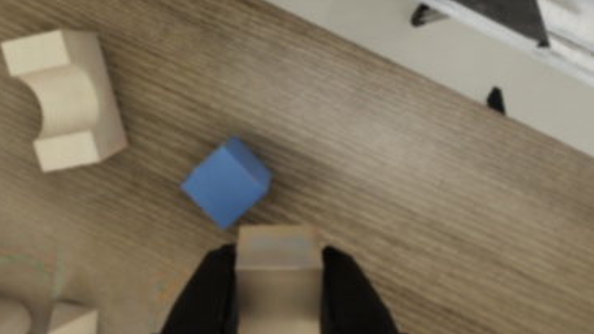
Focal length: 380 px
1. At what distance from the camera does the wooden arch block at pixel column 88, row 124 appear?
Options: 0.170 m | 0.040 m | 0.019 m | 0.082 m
0.170 m
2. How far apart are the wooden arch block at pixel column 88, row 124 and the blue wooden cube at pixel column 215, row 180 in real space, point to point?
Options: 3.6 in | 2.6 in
2.6 in
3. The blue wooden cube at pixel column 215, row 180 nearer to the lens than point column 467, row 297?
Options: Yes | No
Yes
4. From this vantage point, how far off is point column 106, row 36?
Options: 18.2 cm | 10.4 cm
18.2 cm
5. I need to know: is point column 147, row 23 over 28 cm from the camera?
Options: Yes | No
No
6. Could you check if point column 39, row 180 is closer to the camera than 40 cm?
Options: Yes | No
Yes
